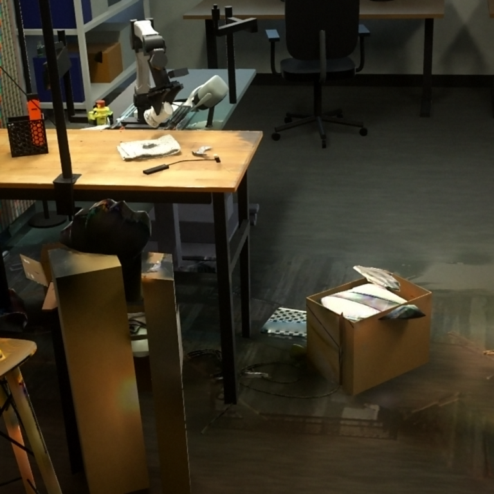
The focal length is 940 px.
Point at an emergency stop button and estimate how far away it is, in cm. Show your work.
Location: (92, 116)
Endpoints: (99, 100), (101, 125)
Size in the image = sqrt((101 - 99)^2 + (125 - 100)^2) = 25 px
Physical size ≈ 10.6 cm
Depth = focal length * physical size / size in the image = 940 * 10.6 / 25 = 398.6 cm
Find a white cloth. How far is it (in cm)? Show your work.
Location: (128, 150)
Endpoints: (119, 154), (178, 143)
Size in the image = sqrt((178 - 119)^2 + (154 - 143)^2) = 60 px
Physical size ≈ 22.0 cm
Depth = focal length * physical size / size in the image = 940 * 22.0 / 60 = 344.7 cm
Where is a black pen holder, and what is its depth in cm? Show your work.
Location: (22, 131)
Endpoints: (24, 115), (29, 155)
Size in the image = sqrt((29 - 24)^2 + (155 - 115)^2) = 40 px
Physical size ≈ 15.2 cm
Depth = focal length * physical size / size in the image = 940 * 15.2 / 40 = 357.2 cm
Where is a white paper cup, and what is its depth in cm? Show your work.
Location: (154, 119)
Endpoints: (146, 121), (173, 109)
Size in the image = sqrt((173 - 146)^2 + (121 - 109)^2) = 30 px
Physical size ≈ 11.2 cm
Depth = focal length * physical size / size in the image = 940 * 11.2 / 30 = 350.9 cm
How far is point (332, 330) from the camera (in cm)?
348.1
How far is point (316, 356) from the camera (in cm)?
360.9
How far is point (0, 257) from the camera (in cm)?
397.8
